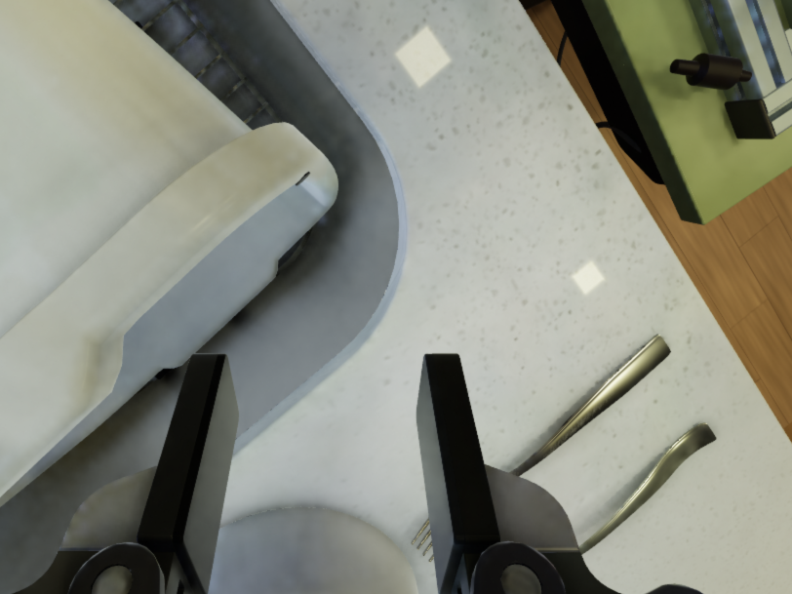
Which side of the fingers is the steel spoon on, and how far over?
right 246 mm

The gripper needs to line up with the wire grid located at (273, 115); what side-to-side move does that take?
left 58 mm

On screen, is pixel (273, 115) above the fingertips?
yes

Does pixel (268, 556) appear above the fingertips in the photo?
no

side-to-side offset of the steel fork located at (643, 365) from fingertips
right 195 mm

